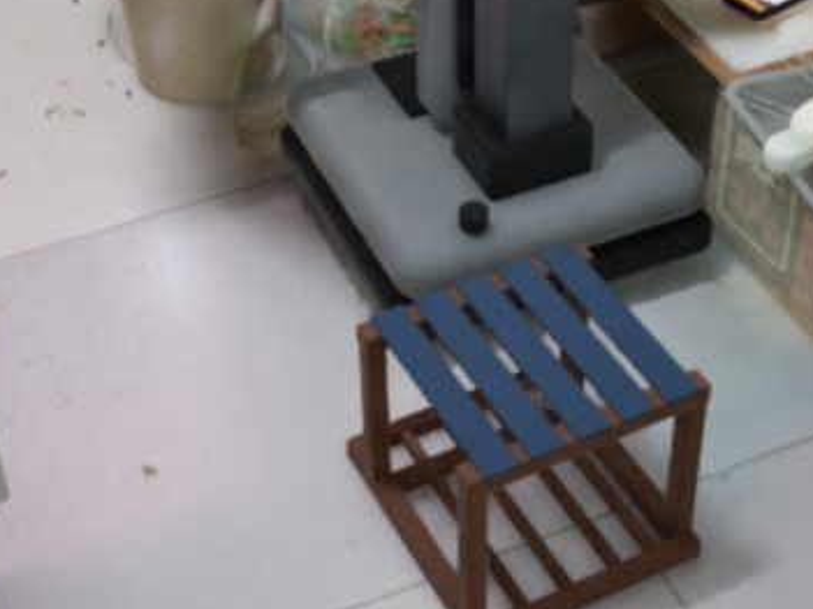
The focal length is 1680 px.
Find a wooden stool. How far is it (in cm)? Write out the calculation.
Location: (529, 443)
Edges: (465, 280), (608, 596)
Size in the image = sqrt((608 - 465)**2 + (596 - 280)**2) = 347 px
True size ~ 40.7 cm
Depth = focal length * true size / size in the image = 1680 * 40.7 / 347 = 197.0 cm
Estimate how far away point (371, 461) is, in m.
2.092
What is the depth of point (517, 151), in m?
2.230
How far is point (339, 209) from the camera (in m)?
2.409
